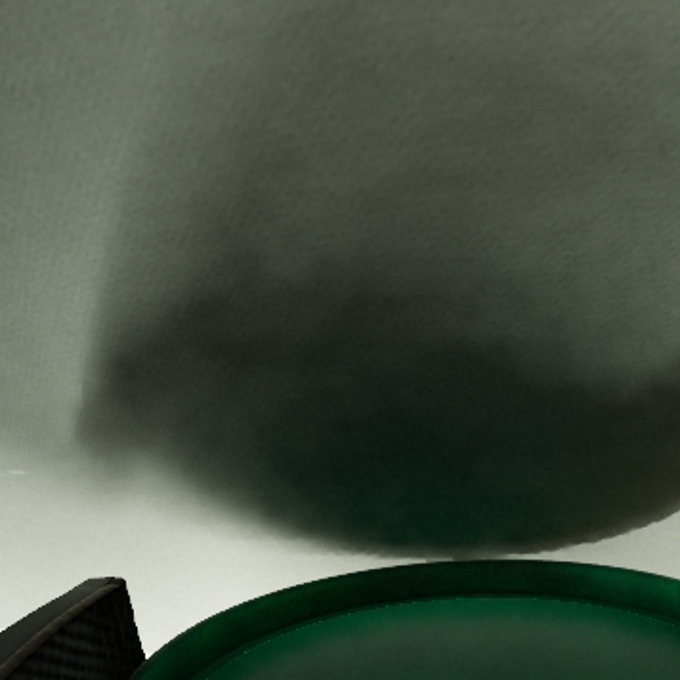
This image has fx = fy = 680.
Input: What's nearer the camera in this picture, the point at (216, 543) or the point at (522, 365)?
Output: the point at (522, 365)
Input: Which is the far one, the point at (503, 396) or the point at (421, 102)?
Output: the point at (503, 396)
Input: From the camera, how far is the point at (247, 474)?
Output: 92 mm
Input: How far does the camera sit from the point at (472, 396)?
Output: 72 mm
